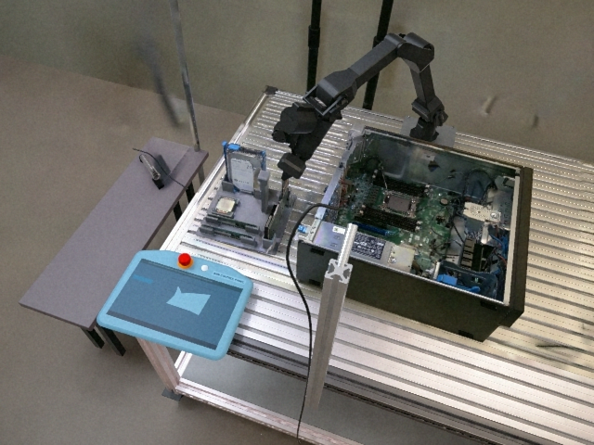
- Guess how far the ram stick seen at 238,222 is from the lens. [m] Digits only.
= 1.16
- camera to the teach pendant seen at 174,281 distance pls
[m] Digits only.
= 1.05
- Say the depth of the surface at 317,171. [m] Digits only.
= 1.33
